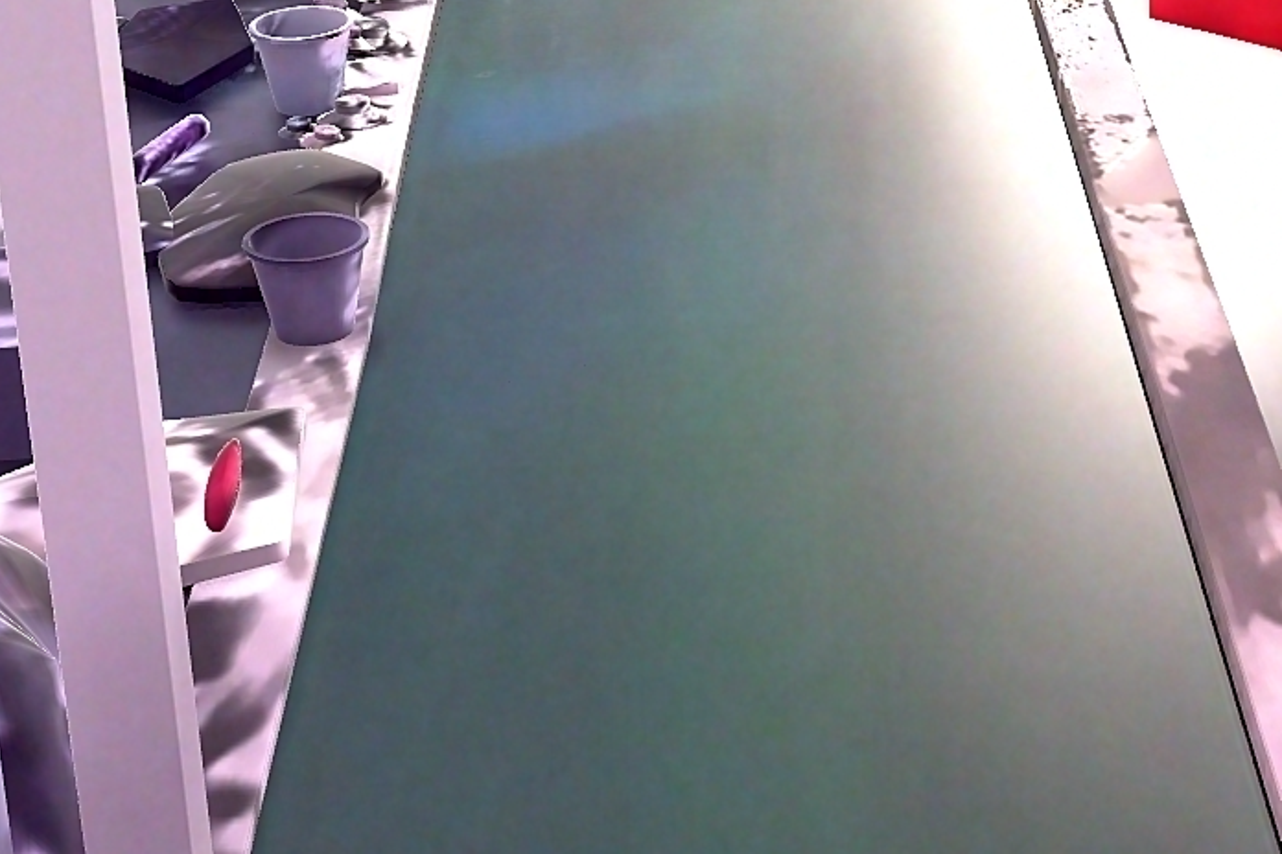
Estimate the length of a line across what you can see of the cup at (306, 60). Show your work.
Physical span ≈ 5.3 cm
Endpoints: (261, 60), (345, 60)
Apparent span = 345 - 261 = 84 px
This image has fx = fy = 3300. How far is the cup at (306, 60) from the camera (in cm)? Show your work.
Distance from the camera = focal length * physical span / apparent span = 3300 * 5.3 / 84 = 208.2 cm
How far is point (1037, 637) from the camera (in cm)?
144.5
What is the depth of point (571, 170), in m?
2.005
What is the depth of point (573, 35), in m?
2.240
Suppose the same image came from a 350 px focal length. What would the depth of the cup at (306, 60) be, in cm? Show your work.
Distance from the camera = focal length * physical span / apparent span = 350 * 5.3 / 84 = 22.1 cm
